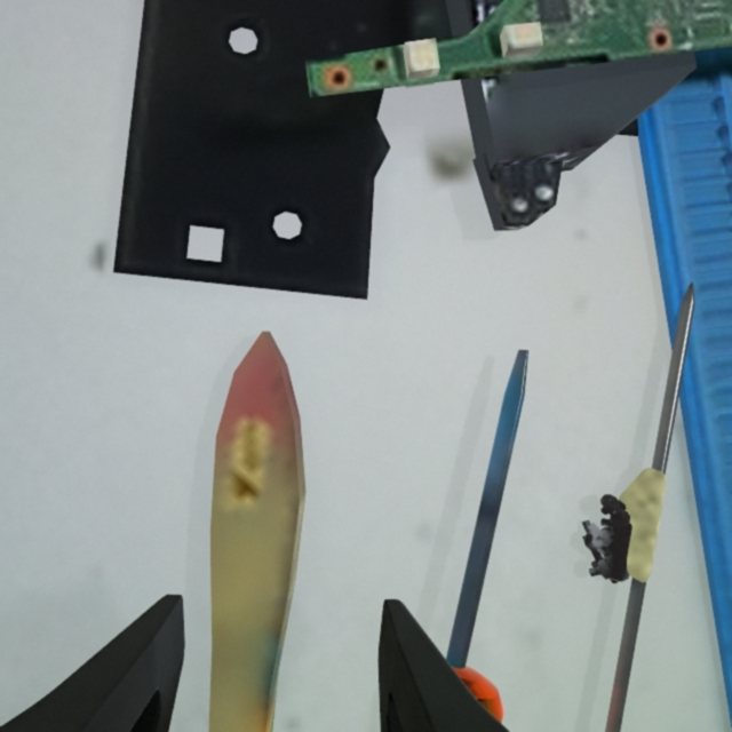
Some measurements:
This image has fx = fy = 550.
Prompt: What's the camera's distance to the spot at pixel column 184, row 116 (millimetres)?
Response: Looking through the camera, the spot at pixel column 184, row 116 is about 124 millimeters away.

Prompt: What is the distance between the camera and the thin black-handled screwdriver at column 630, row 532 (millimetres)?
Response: The range from the camera to the thin black-handled screwdriver at column 630, row 532 is 127 millimeters.

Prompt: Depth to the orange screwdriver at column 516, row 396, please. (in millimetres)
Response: From the lens, the orange screwdriver at column 516, row 396 is about 121 millimeters away.

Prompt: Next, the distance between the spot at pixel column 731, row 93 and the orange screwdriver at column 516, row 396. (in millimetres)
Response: The spot at pixel column 731, row 93 and the orange screwdriver at column 516, row 396 are 93 millimeters apart.

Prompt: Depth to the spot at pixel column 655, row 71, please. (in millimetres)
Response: The estimated depth of the spot at pixel column 655, row 71 from the camera is 120 millimeters.

